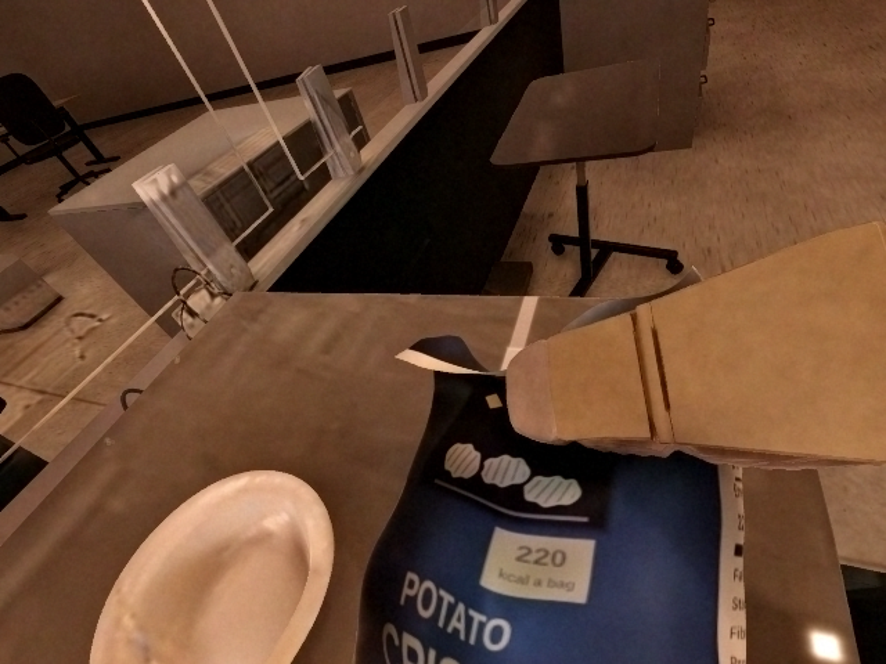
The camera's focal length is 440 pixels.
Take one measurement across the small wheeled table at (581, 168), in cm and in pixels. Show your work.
True span ~ 69.4 cm
Edge pixels: (570, 72), (594, 280)
Apparent span = sqrt((594 - 570)**2 + (280 - 72)**2) = 209 px
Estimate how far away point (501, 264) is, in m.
1.86
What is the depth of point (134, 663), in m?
0.26
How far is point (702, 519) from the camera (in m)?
0.12
